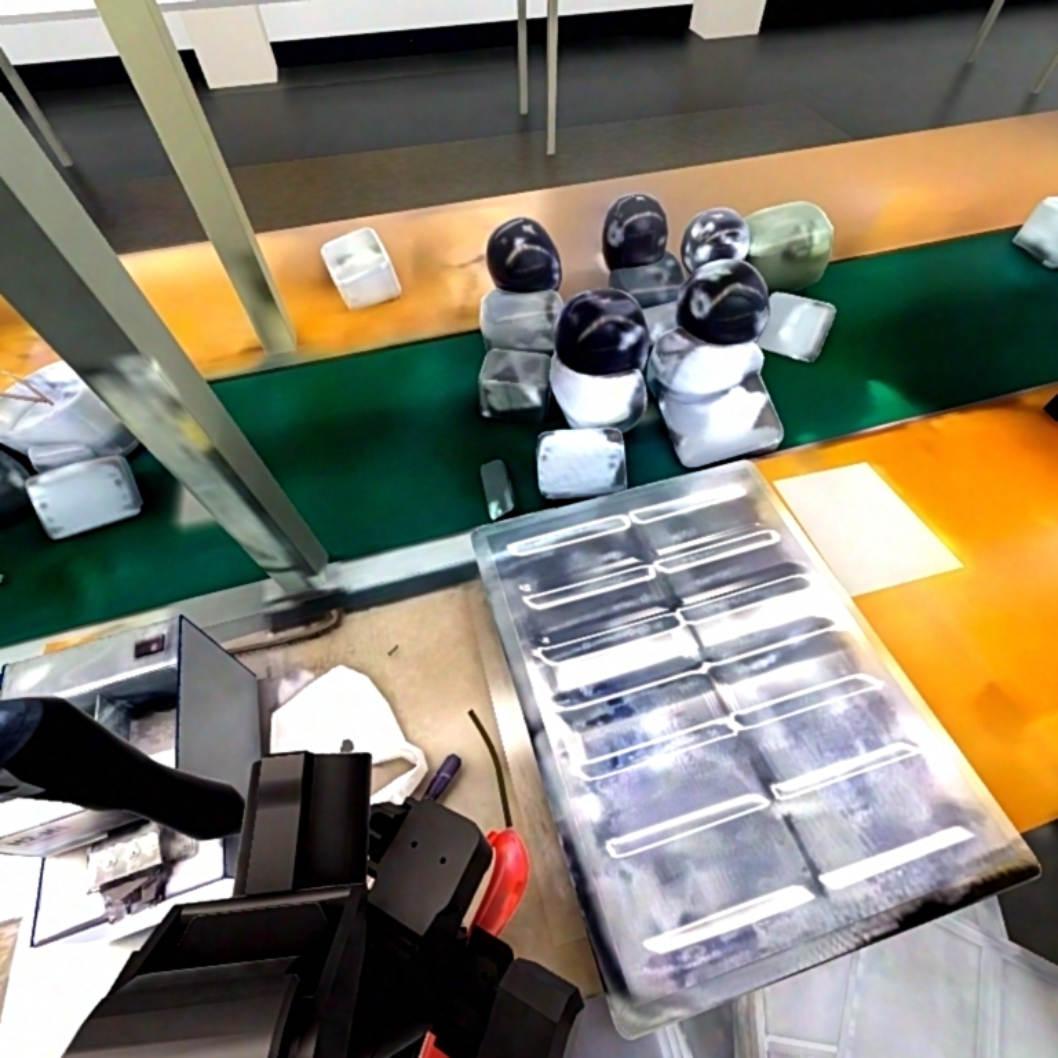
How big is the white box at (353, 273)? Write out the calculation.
Physical span ≈ 9.4 cm
Edges: (334, 282), (388, 257)
Span in the image = √((388 − 334)² + (282 − 257)²) = 60 px
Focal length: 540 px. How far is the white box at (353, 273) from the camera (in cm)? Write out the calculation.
Distance = focal length × physical span ÷ span in the image = 540 × 9.4 ÷ 60 = 84.6 cm
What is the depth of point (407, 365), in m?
0.85
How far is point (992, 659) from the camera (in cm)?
56.1
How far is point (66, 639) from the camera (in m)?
0.59
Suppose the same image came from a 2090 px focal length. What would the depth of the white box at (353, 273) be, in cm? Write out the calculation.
Distance = focal length × physical span ÷ span in the image = 2090 × 9.4 ÷ 60 = 327.4 cm
